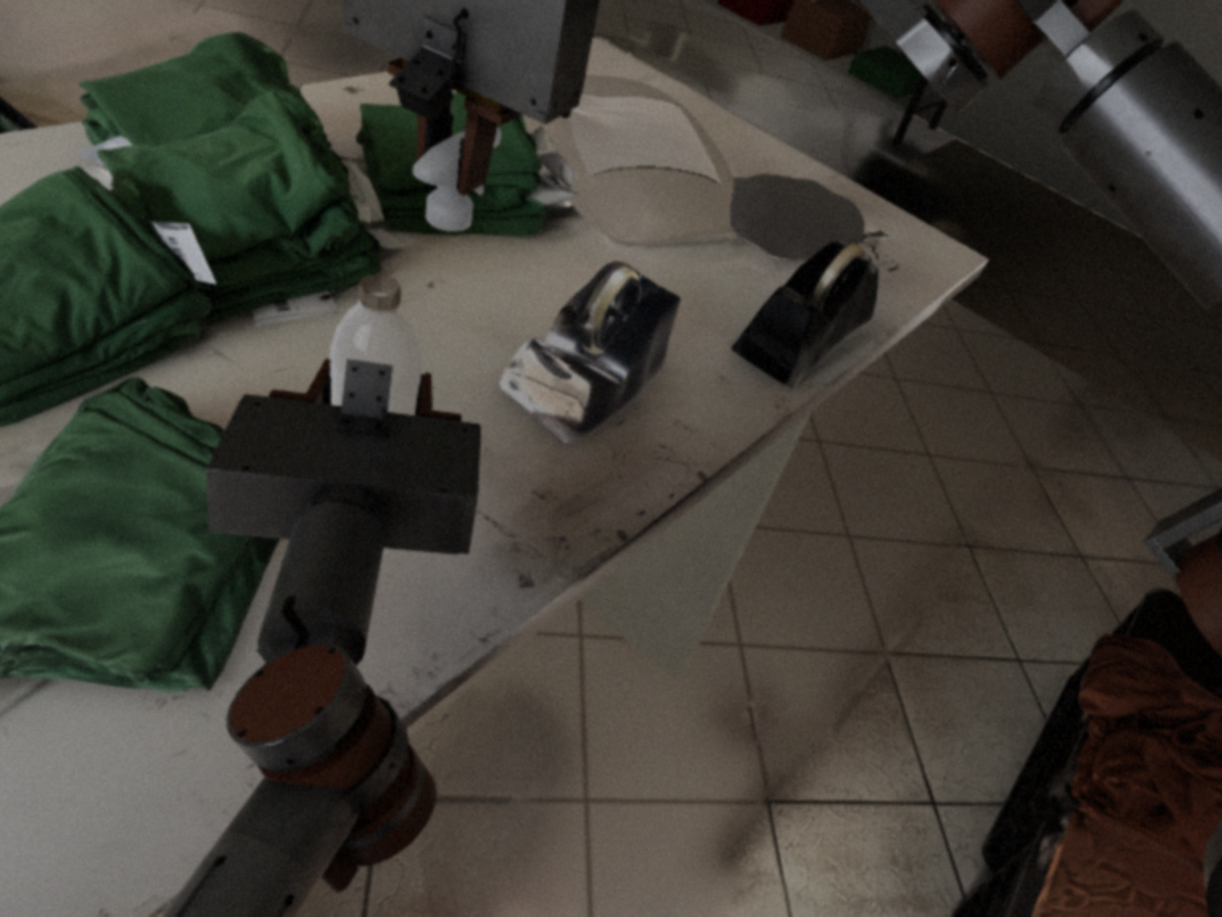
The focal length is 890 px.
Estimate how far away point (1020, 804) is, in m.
1.502
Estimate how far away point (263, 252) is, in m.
0.794
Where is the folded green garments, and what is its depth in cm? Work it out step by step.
Position in the image: (250, 193)
Opposite edges: (146, 214), (329, 152)
Span in pixels = sqrt((329 - 146)**2 + (214 - 152)**2) = 193 px
True span ~ 16.7 cm
Depth = focal length * true span / span in pixels = 890 * 16.7 / 193 = 77.0 cm
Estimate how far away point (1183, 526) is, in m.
0.522
